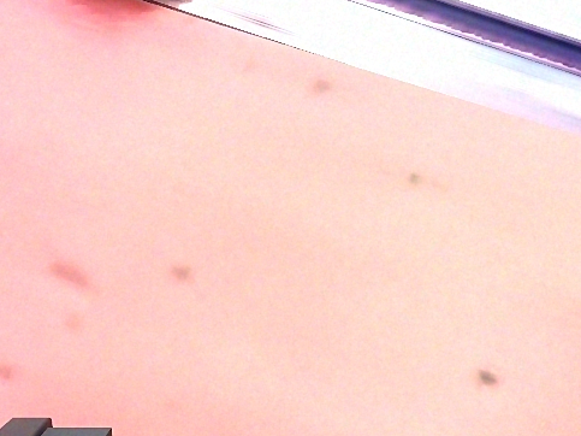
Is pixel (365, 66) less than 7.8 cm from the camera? no
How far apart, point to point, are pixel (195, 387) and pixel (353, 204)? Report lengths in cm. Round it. About 6 cm.
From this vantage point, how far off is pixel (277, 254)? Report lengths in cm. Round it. That's 14 cm.
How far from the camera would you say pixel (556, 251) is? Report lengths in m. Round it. That's 0.14 m.
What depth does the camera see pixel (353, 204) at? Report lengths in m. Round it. Depth: 0.14 m.
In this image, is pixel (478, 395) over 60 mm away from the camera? yes
